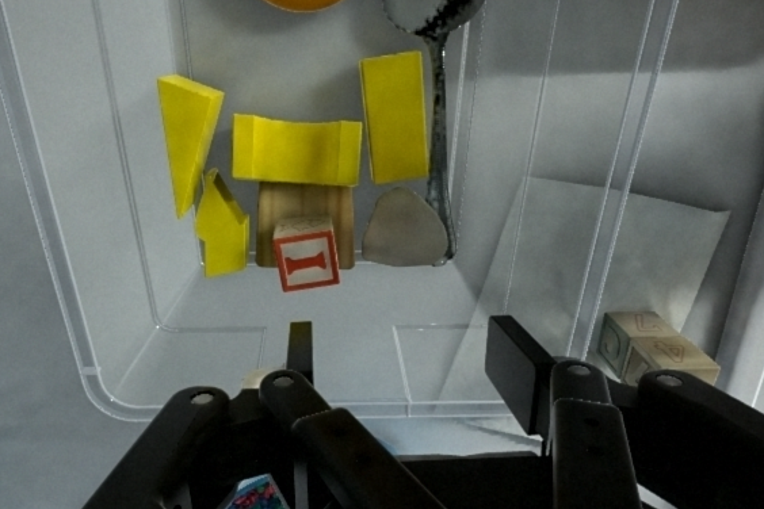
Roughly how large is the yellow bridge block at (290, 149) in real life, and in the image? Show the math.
Actual size ≈ 6.2 cm
Edges: (231, 146), (360, 154)
Apparent size = √((360 - 231)² + (154 - 146)²) = 129 px
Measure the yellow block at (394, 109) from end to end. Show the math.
Actual size ≈ 5.9 cm
Edges: (389, 55), (402, 179)
Apparent size = √((402 - 389)² + (179 - 55)²) = 125 px
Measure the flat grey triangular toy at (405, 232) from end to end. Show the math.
Actual size ≈ 4.6 cm
Edges: (405, 187), (405, 266)
Apparent size = 266 - 187 = 79 px
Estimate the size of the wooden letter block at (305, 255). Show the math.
Actual size ≈ 4.0 cm
Edges: (300, 216), (310, 288)
Apparent size = √((310 - 300)² + (288 - 216)²) = 73 px
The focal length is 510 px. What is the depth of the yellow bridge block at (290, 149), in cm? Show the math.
Distance from the camera = focal length · actual size / apparent size = 510 · 6.2 / 129 = 24.5 cm
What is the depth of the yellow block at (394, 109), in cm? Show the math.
Distance from the camera = focal length · actual size / apparent size = 510 · 5.9 / 125 = 24.1 cm
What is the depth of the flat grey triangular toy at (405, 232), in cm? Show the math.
Distance from the camera = focal length · actual size / apparent size = 510 · 4.6 / 79 = 29.7 cm
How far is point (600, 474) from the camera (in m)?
0.082
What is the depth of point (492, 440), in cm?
36.6
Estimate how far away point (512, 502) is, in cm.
8.6
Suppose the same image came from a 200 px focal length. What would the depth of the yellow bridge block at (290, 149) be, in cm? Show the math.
Distance from the camera = focal length · actual size / apparent size = 200 · 6.2 / 129 = 9.6 cm
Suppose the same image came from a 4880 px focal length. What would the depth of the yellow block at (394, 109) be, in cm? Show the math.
Distance from the camera = focal length · actual size / apparent size = 4880 · 5.9 / 125 = 230.3 cm
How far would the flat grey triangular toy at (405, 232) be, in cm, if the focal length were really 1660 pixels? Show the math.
Distance from the camera = focal length · actual size / apparent size = 1660 · 4.6 / 79 = 96.7 cm
